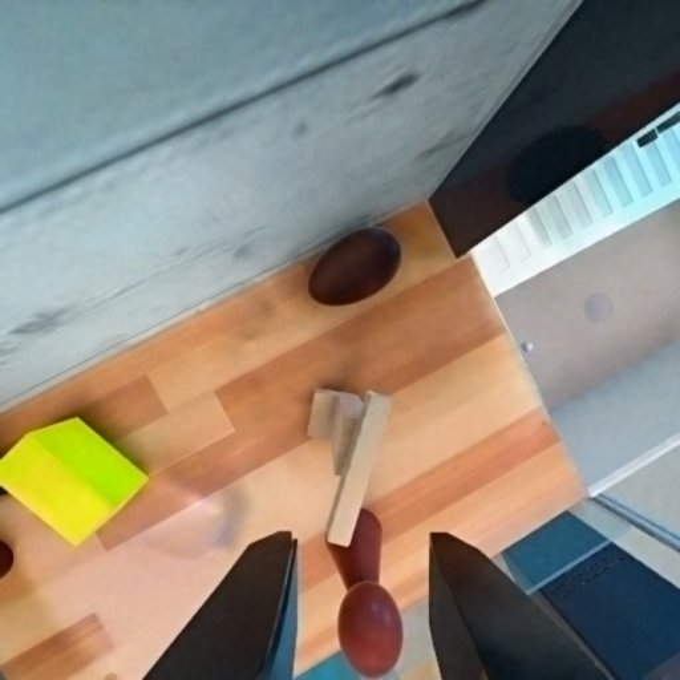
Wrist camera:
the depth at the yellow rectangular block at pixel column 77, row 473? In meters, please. roughly 0.138 m
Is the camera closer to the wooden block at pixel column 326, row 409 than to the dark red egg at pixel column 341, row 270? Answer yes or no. no
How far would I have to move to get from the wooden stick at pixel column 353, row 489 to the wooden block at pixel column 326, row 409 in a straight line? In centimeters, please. roughly 5.7 cm
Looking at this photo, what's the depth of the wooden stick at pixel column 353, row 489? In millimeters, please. roughly 111 mm
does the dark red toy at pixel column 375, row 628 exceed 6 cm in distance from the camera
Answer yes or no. yes
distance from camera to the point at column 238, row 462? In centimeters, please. roughly 17.3 cm
